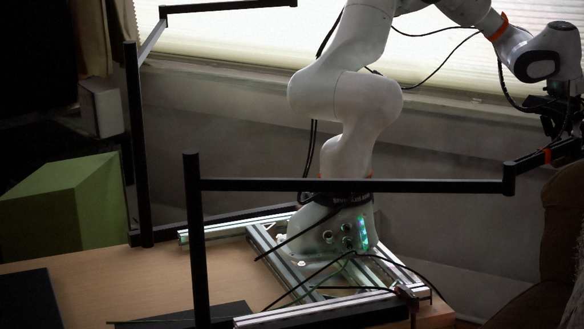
Estimate the depth separation of pixel <443, 283> relative to pixel <394, 12>. Answer in a sentence. -> It's 1.30 metres farther away.
Estimate the distance that separates pixel <443, 283> and pixel <563, 299>. Tell me briefly. -> Just about 0.92 metres.
At what distance from the camera does pixel <563, 299> appear? Tell me briefly. -> 2.85 metres from the camera.
